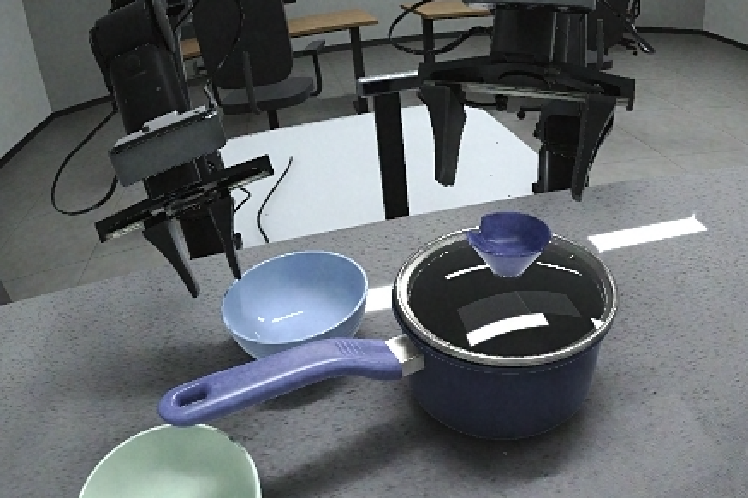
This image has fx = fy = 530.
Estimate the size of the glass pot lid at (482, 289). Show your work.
Actual span ≈ 16.6 cm
Endpoints: (394, 289), (617, 289)
Span in pixels = 617 - 394 = 223 px
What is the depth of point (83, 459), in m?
0.38
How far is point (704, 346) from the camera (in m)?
0.44
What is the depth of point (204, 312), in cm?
53.7
